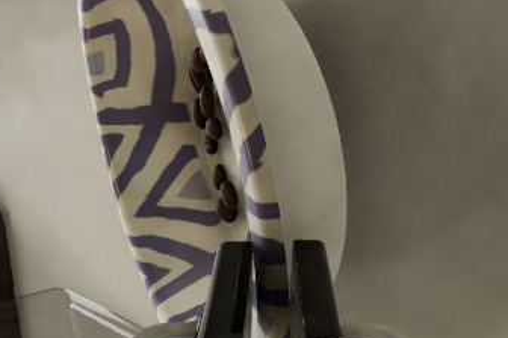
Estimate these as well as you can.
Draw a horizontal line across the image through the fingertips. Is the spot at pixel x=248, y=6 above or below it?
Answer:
above
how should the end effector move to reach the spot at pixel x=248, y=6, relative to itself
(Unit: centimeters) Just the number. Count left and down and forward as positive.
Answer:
(0.3, -5.1, 3.3)
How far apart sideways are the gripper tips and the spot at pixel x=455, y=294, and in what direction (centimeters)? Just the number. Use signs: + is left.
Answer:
-5.2
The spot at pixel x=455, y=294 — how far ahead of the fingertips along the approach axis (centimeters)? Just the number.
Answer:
3.0
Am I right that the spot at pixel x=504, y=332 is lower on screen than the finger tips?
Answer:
yes
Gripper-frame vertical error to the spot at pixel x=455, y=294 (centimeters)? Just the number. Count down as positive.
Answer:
2.3
